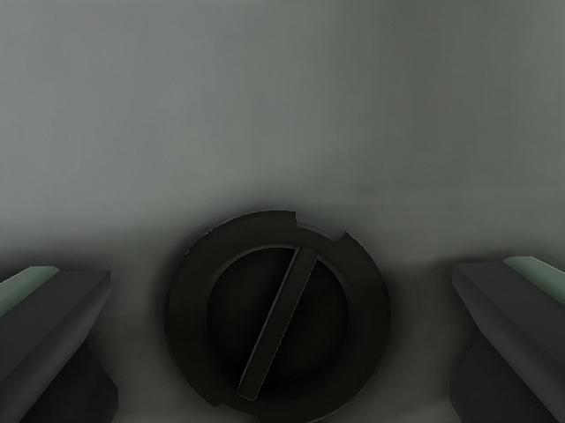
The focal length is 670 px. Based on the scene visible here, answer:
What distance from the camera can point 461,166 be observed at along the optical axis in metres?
0.102

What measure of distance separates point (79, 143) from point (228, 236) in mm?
27

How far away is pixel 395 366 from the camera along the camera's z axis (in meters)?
0.107

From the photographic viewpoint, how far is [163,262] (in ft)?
0.342

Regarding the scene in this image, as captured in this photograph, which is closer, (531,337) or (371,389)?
(531,337)

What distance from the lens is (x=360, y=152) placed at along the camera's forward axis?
4.00 inches

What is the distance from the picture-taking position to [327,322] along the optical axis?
104 mm

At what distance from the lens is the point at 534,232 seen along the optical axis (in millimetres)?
104

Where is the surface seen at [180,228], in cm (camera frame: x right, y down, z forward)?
(-1.6, 0.3, 10.3)

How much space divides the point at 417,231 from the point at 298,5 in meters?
0.039

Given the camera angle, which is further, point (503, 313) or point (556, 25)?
point (556, 25)

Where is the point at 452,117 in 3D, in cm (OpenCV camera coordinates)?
(2.6, -1.4, 10.1)

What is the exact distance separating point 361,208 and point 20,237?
53mm

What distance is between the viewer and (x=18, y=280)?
0.290 feet

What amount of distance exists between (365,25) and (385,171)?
22 mm

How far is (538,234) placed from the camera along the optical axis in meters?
0.104
